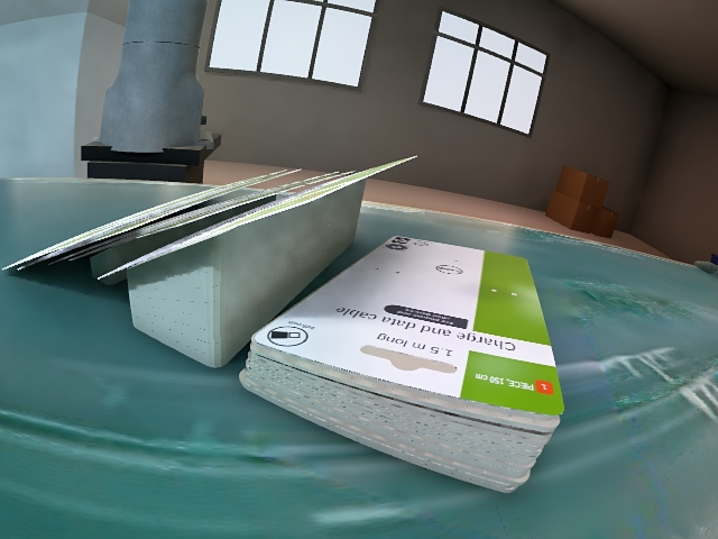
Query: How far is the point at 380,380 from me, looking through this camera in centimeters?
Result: 10.1
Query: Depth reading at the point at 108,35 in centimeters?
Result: 71.8
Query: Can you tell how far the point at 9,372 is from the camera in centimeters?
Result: 8.6
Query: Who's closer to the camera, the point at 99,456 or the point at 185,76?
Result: point at 99,456
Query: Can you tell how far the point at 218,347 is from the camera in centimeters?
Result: 11.9
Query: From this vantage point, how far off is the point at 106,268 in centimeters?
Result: 14.6
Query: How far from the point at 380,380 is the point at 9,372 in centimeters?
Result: 13.3
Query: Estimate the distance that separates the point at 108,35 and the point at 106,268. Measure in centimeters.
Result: 105.7
